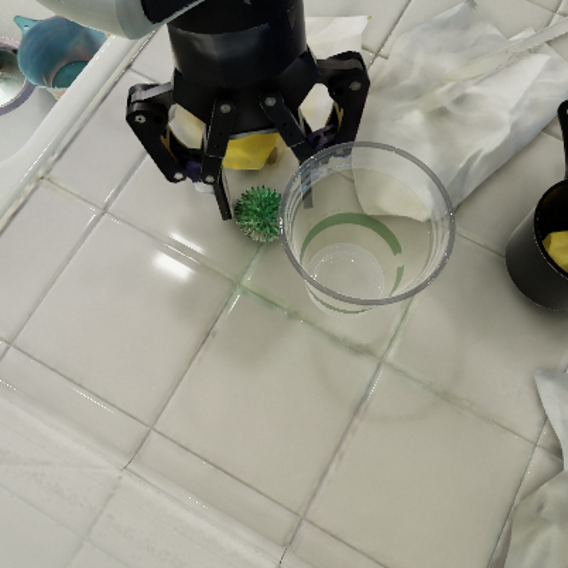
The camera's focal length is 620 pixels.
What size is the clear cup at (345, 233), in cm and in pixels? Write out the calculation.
Real size ≈ 9.4 cm
Endpoints: (291, 261), (443, 185)
Apparent size = √((443 − 291)² + (261 − 185)²) = 170 px
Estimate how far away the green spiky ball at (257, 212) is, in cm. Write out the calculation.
Real size ≈ 3.8 cm
Endpoints: (256, 240), (258, 185)
Apparent size = √((258 − 256)² + (240 − 185)²) = 55 px
Depth = focal length × real size / apparent size = 620 × 3.8 / 55 = 42.8 cm
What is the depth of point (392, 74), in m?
0.487
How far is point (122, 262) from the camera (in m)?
0.438
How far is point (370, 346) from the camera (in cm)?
42.1
